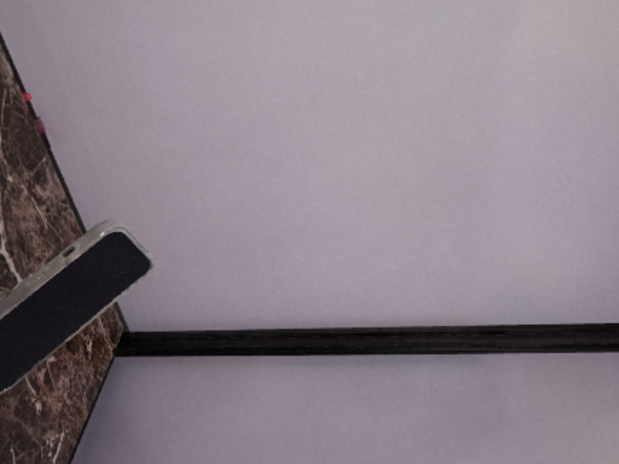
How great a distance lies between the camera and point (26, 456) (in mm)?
516

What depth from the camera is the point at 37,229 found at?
0.560 metres

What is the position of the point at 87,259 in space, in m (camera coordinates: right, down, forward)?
(-0.146, 0.018, 0.311)

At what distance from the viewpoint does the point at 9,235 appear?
0.508m

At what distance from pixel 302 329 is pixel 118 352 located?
32.0 cm

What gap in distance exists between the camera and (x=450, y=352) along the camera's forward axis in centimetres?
79.5

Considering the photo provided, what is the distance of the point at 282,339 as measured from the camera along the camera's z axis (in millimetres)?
805

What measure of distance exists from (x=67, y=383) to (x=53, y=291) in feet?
1.199

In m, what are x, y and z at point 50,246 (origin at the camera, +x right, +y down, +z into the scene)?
(-0.322, 0.019, 0.584)

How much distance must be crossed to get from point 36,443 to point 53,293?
335 mm

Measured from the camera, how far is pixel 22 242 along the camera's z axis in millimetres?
529

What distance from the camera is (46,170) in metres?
0.584

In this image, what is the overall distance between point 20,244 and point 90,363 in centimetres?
22.0

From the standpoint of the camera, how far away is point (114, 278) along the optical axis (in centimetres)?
34.6

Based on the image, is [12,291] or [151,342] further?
[151,342]
